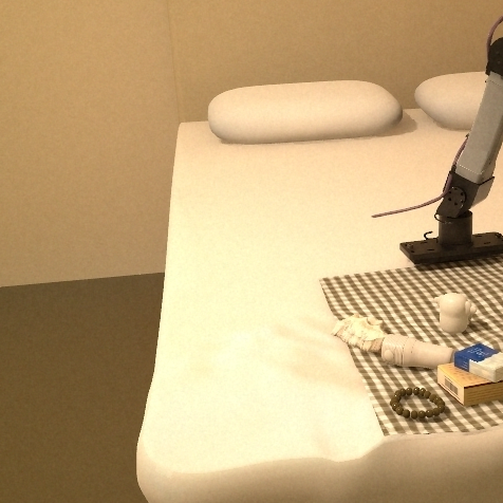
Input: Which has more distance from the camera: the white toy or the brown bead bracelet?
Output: white toy
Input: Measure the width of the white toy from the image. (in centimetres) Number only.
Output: 5.8
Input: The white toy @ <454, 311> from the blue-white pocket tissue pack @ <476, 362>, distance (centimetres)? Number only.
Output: 20.2
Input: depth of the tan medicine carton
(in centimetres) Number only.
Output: 110.4
